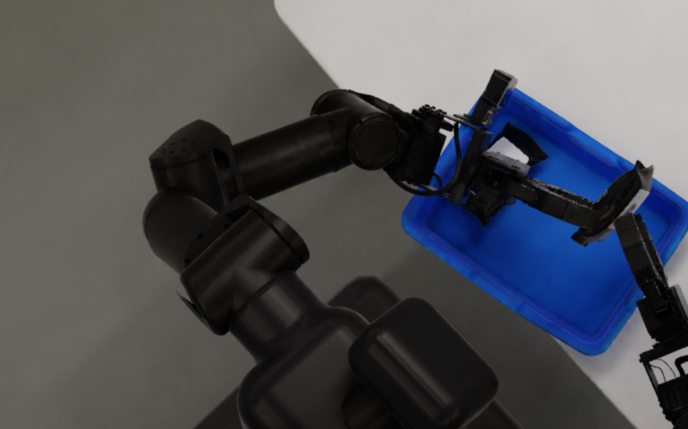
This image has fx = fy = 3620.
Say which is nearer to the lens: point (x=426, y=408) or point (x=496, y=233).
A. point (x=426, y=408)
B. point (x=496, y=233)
A
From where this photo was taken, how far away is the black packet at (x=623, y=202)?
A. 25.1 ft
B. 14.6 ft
B
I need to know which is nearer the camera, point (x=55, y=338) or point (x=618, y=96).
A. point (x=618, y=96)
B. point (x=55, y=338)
A
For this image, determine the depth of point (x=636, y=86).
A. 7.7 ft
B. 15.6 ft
B
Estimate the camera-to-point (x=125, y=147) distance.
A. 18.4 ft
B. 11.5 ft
A
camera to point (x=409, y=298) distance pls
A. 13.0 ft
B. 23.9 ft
A
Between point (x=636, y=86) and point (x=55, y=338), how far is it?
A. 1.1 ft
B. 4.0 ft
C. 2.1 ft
B
